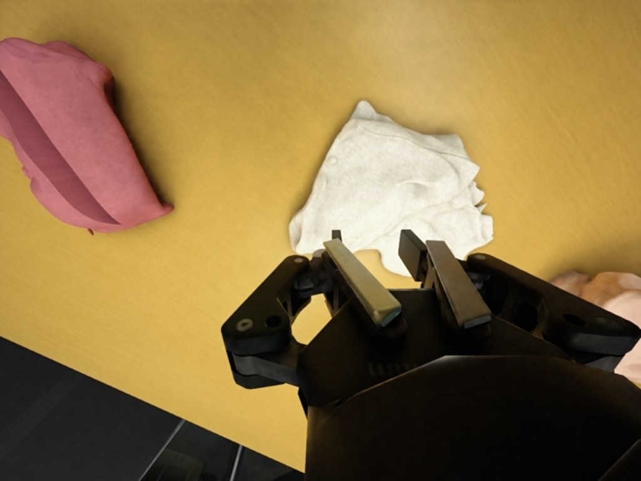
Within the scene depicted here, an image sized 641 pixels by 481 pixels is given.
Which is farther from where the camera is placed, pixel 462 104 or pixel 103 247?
pixel 103 247

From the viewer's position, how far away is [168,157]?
0.901 ft

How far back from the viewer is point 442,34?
22.9 centimetres

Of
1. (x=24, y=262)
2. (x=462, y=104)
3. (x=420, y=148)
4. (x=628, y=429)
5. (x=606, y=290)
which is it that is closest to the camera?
(x=628, y=429)

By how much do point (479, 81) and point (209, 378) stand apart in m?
0.608

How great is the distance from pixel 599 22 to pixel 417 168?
0.230m

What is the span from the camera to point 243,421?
1.559ft

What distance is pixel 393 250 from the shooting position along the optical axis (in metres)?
0.305

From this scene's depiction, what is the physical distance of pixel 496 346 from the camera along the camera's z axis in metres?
0.069

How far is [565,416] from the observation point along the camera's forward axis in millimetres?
29

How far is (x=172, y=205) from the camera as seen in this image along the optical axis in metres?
0.295

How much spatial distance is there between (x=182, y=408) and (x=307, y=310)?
36.2cm

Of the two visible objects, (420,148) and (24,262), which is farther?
(24,262)

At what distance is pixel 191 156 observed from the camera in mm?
274

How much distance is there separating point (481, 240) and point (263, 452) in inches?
25.24

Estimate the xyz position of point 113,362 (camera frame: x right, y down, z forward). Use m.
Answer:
(-0.378, 0.222, 0.409)

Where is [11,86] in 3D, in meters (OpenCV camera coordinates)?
(-0.274, -0.136, 0.199)

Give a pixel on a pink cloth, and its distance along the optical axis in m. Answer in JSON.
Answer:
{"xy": [72, 95], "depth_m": 0.199}
